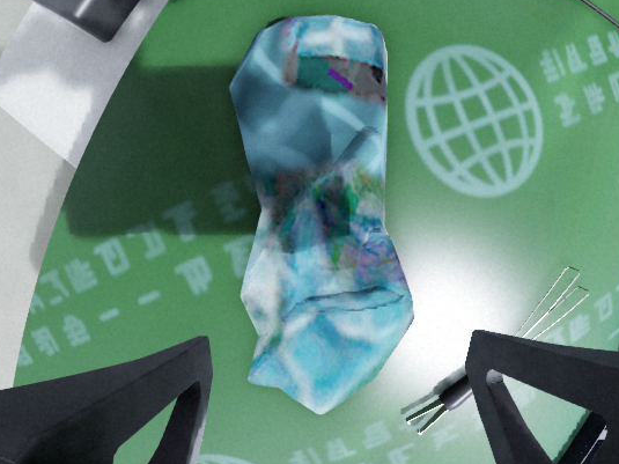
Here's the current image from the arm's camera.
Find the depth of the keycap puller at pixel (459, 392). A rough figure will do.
18 cm
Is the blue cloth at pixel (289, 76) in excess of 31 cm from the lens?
no
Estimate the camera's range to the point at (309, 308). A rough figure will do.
17 cm
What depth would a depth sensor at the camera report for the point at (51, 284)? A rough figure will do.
18 cm
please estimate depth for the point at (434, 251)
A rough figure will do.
18 cm
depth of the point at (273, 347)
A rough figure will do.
18 cm
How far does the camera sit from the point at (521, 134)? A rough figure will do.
17 cm
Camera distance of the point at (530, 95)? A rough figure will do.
17 cm
